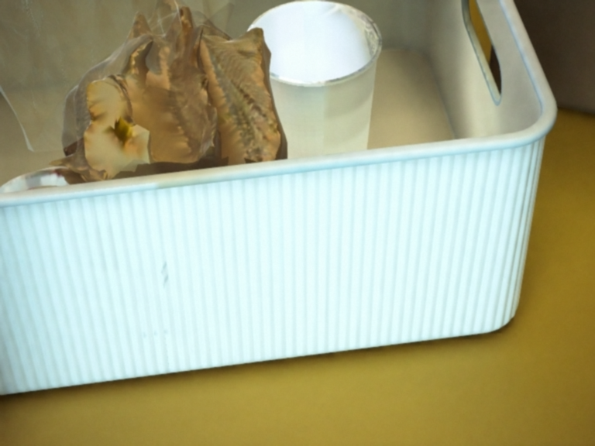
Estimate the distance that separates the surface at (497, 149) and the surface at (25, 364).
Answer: Approx. 28.9 centimetres.
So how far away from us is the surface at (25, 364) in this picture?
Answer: Approx. 89.4 centimetres.
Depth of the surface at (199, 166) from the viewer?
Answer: Approx. 83.1 centimetres.
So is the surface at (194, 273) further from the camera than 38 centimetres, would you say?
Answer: Yep.
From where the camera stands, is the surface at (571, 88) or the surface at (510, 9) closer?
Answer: The surface at (510, 9).
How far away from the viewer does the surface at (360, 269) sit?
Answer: Approx. 88.0 centimetres.
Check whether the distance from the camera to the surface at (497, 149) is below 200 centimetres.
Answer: Yep.
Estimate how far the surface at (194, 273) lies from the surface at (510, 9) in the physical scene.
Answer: Approx. 23.3 centimetres.
